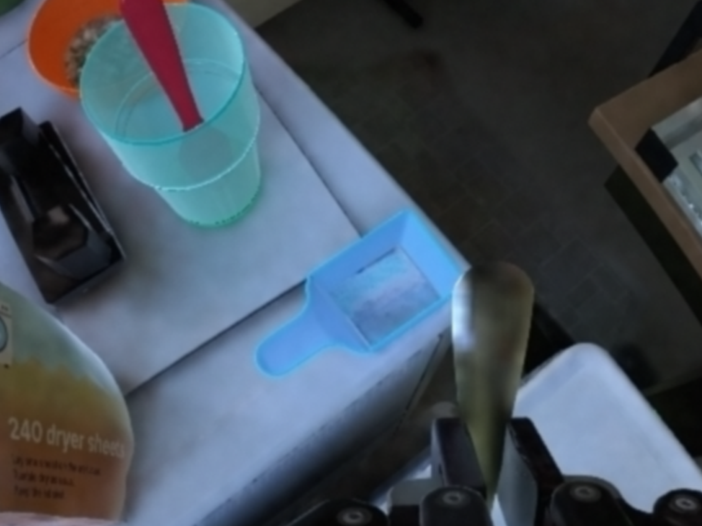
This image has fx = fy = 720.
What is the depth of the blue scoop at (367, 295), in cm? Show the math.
Physical size: about 12.8 cm
Endpoints: (259, 368), (440, 247)
Size in the image = sqrt((440 - 259)^2 + (368 - 247)^2) = 218 px
Distance from the camera = focal length * physical size / size in the image = 720 * 12.8 / 218 = 42.3 cm
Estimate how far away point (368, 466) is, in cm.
133.8
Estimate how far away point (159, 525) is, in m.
0.429
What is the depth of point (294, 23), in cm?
153.0
